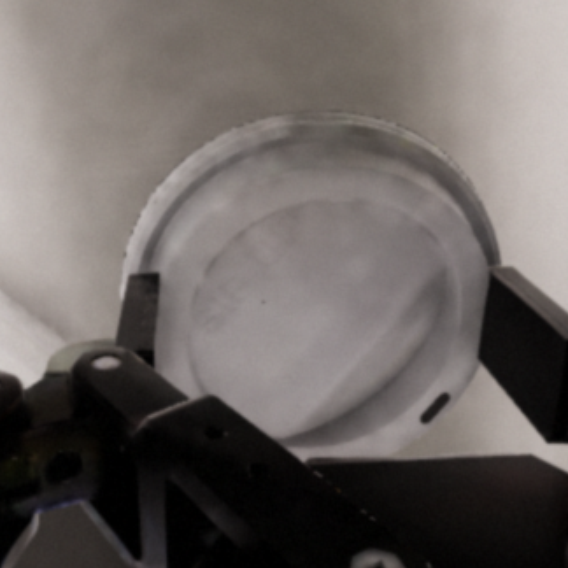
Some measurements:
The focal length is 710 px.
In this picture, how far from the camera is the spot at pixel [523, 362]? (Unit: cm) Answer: Roughly 14.7 cm.
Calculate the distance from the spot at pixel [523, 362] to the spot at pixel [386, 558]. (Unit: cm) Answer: Roughly 8.4 cm.
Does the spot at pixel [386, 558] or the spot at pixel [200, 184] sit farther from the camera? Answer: The spot at pixel [200, 184].
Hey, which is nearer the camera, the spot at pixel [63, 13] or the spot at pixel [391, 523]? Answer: The spot at pixel [391, 523].
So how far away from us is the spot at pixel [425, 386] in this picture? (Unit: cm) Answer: Roughly 17.0 cm.
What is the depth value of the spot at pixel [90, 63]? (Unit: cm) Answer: Roughly 19.3 cm.
